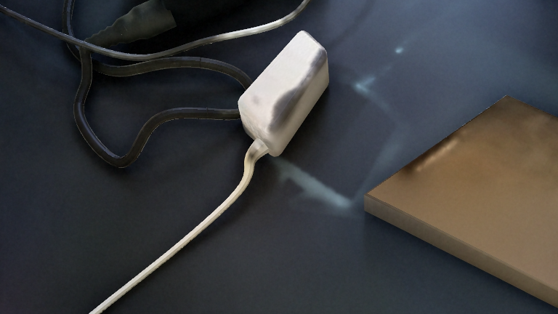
**how far is it the point at [407, 61] to the white plug adapter at [302, 75]
Use centimeters.**
6.9

**the depth at the black power cable at [171, 51]? Use centimeters.**
59.5

**How far from the camera would you say the white plug adapter at [302, 75] is? Use centimeters.**
57.4

**How far does the point at [410, 41] lie from the point of view of this shot? Use centimeters.**
61.3

